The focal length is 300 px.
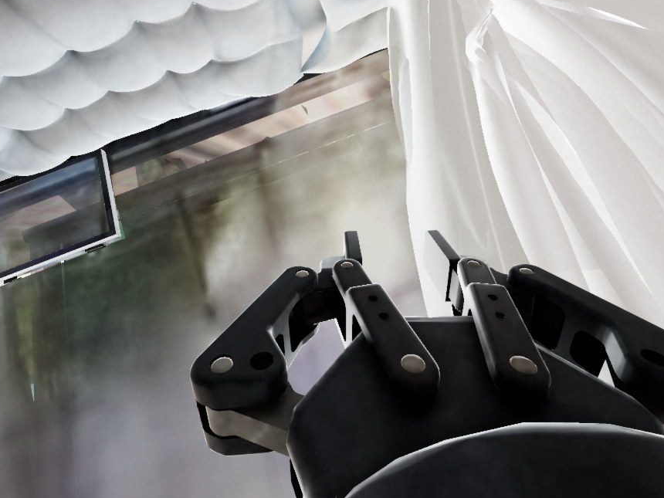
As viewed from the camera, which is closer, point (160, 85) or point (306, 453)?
point (306, 453)

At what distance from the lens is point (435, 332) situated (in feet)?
0.31

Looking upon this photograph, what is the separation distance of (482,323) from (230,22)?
1.190 ft

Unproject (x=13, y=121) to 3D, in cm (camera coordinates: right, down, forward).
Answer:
(-34.2, -14.1, 31.5)

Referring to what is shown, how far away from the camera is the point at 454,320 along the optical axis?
10.0 cm

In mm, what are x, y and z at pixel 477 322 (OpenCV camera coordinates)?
(44, 21, 93)

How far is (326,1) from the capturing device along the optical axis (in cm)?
30.3

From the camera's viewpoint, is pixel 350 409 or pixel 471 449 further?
pixel 350 409

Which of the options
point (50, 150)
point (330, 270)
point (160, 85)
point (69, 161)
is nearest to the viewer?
point (330, 270)

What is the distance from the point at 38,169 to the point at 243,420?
512 millimetres

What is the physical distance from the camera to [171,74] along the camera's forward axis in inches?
13.77

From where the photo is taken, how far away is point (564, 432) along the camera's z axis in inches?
1.60

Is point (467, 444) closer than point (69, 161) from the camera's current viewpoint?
Yes

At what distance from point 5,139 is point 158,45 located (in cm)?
22.1

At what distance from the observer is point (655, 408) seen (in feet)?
0.26

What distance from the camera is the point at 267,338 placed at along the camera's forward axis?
0.09 metres

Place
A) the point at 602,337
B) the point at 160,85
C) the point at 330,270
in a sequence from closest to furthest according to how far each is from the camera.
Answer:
the point at 602,337
the point at 330,270
the point at 160,85

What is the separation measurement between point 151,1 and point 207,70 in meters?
0.11

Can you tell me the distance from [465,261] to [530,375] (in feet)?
0.20

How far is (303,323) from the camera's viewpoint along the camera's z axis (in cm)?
12.6

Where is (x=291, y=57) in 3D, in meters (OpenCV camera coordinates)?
(-0.053, -0.257, 0.374)

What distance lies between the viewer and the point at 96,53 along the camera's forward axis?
0.28 meters
